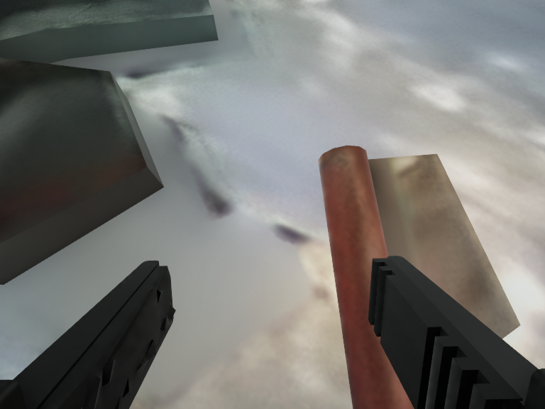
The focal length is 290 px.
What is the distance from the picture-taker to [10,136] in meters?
0.131

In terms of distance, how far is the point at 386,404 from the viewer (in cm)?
8.3

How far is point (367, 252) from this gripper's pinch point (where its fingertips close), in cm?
4.3

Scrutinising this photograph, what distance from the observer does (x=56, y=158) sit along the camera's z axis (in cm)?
12.8

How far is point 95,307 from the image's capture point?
5.0cm

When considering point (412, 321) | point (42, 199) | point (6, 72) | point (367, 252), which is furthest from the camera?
point (6, 72)

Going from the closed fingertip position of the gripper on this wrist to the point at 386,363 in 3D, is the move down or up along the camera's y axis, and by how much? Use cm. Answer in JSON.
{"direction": "down", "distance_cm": 2.6}

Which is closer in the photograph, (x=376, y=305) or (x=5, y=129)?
(x=376, y=305)

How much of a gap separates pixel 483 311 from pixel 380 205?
0.054 m

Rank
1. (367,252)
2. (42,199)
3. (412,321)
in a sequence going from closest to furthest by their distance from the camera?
1. (412,321)
2. (367,252)
3. (42,199)

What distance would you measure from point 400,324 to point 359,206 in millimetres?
55

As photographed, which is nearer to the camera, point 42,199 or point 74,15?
point 42,199

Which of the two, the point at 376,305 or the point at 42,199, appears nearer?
the point at 376,305

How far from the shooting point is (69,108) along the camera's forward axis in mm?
140

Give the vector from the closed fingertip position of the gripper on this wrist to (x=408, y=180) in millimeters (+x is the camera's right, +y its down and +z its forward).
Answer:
(60, -31, 62)

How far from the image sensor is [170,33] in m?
0.176

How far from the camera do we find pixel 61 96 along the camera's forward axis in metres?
0.142

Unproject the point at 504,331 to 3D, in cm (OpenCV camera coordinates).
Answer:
(8.6, 4.7, 10.8)

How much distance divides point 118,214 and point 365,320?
0.120 meters

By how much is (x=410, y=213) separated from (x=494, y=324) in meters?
0.050

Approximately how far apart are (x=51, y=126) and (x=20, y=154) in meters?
0.018

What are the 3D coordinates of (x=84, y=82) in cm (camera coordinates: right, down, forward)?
(-9.4, -6.1, 14.7)

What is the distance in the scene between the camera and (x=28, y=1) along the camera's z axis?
17.1 cm

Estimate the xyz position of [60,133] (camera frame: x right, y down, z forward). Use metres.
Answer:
(-0.097, -0.033, 0.133)

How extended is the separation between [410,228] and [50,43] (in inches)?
8.57

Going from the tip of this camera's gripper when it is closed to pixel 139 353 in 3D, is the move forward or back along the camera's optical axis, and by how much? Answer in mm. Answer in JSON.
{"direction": "back", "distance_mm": 17}

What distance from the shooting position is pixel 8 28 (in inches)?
6.39
